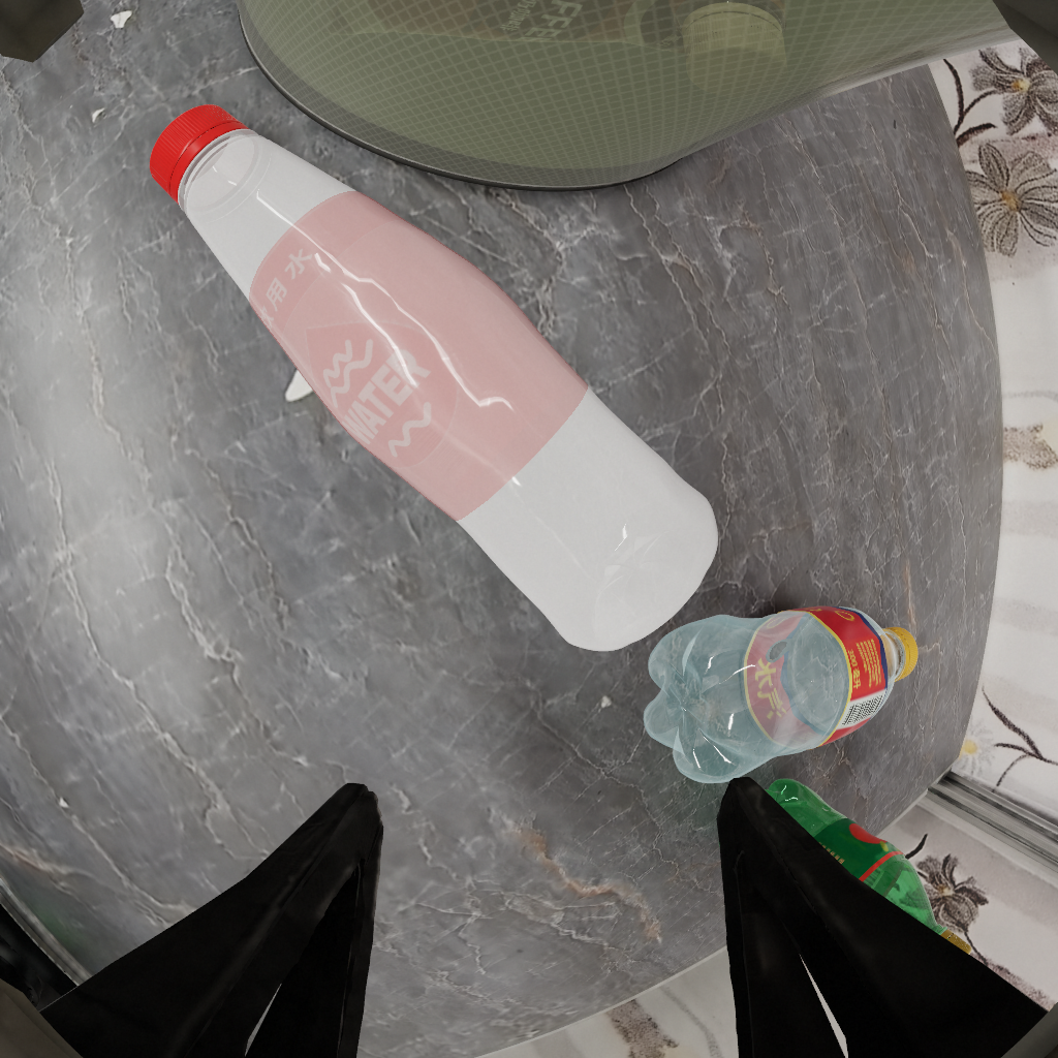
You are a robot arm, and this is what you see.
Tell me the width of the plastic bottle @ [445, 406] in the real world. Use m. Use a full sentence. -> The plastic bottle @ [445, 406] is roughly 0.051 m across.
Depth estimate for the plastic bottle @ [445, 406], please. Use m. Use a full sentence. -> The plastic bottle @ [445, 406] lies at roughly 0.114 m from the camera.
